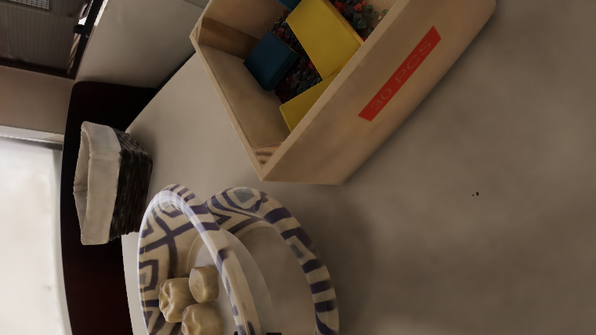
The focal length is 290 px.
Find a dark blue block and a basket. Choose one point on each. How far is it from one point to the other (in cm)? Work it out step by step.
Dark blue block: pixel (269, 61), depth: about 18.0 cm
Basket: pixel (119, 196), depth: about 33.6 cm
Offset across the image: about 22.3 cm
Depth offset = 33.6 - 18.0 = 15.6 cm
Straight-line distance = sqrt(offset across the image^2 + depth offset^2) = sqrt(22.3^2 + 15.6^2) = 27.2 cm
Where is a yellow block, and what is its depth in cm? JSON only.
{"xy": [320, 44], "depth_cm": 15.3}
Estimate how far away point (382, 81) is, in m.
0.103
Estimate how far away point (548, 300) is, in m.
0.068
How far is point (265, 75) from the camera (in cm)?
17.9
